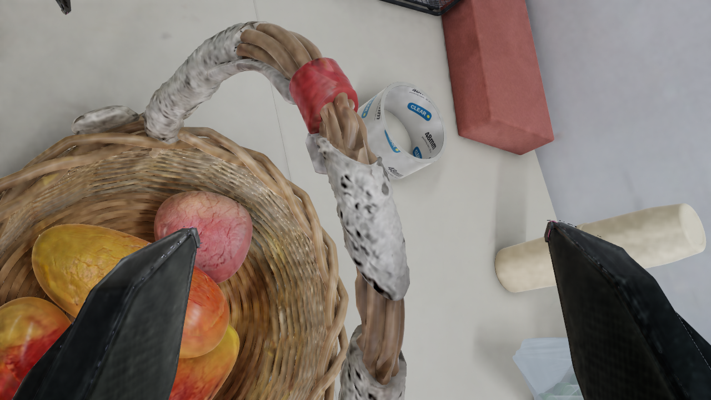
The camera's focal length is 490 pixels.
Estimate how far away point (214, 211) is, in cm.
29.8
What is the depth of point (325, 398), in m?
0.267
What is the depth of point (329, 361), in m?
0.275
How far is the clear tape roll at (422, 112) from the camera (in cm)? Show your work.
Real size ≈ 8.3 cm
Opposite edges: (383, 89), (423, 167)
Size in pixels = √((423 - 383)² + (167 - 89)²) = 88 px
Distance from the camera = focal length × real size / size in pixels = 490 × 8.3 / 88 = 46.2 cm
